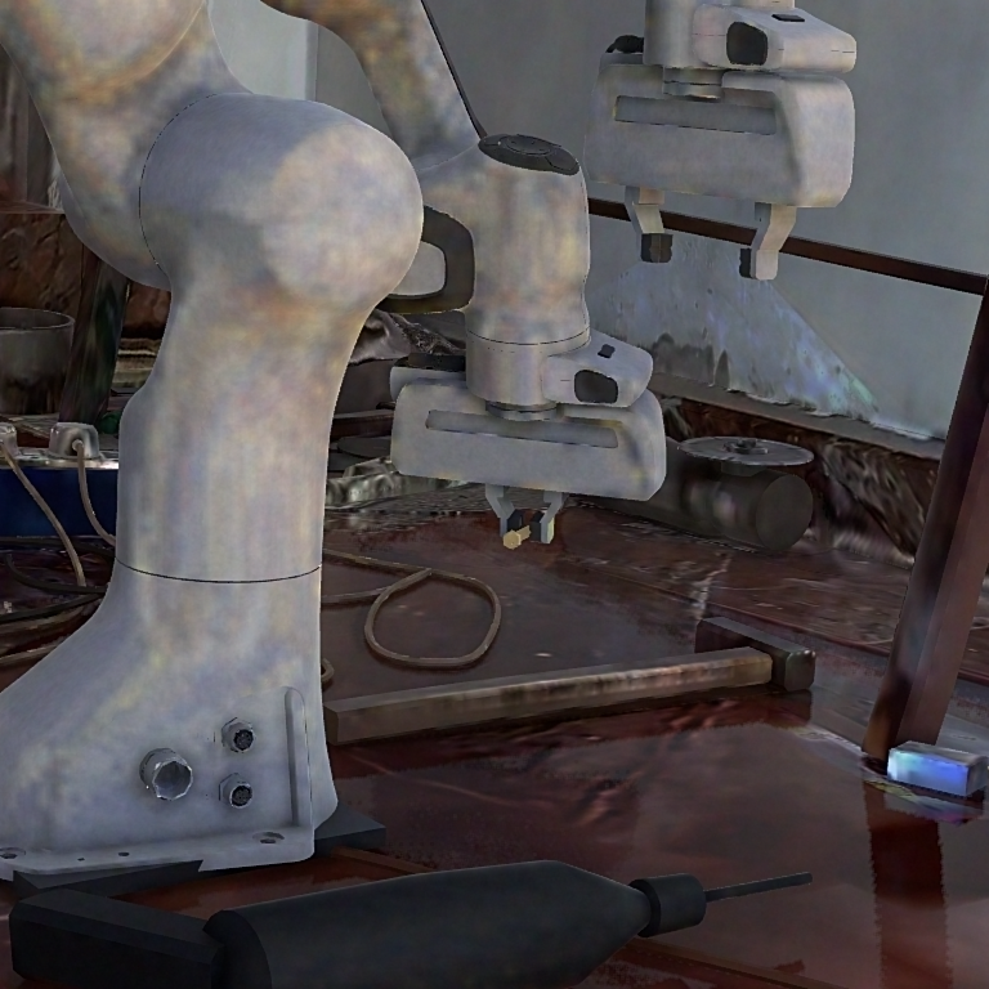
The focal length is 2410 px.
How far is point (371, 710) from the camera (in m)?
1.475
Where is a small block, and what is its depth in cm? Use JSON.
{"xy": [927, 759], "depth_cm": 145.3}
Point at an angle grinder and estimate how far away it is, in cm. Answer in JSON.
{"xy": [747, 489], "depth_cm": 207.9}
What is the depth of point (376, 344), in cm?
252.4
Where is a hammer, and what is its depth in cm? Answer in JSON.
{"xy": [527, 696], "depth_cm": 153.9}
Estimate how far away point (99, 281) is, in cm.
238.8
